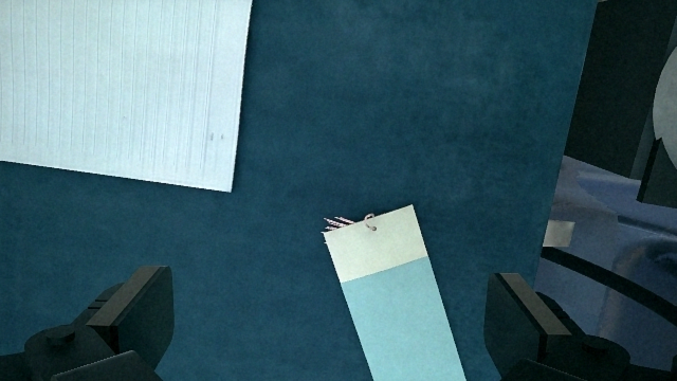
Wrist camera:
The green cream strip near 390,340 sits 0.422m from the camera.
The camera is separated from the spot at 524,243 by 0.412m.
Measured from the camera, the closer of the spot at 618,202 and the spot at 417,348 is the spot at 417,348.
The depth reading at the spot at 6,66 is 0.368m.
